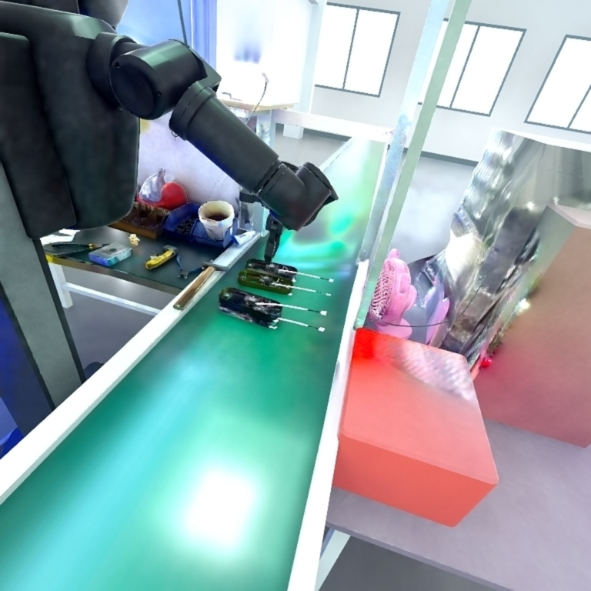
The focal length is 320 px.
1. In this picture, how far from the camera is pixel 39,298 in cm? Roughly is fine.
approx. 58cm
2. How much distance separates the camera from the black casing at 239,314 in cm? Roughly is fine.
approx. 89cm
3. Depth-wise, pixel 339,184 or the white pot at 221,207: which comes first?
the white pot at 221,207
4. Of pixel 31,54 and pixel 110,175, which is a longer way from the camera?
pixel 110,175
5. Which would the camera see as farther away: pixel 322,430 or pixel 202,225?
pixel 202,225
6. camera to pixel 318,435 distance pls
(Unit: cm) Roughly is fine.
approx. 64cm
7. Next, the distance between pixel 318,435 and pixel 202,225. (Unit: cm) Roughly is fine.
approx. 93cm
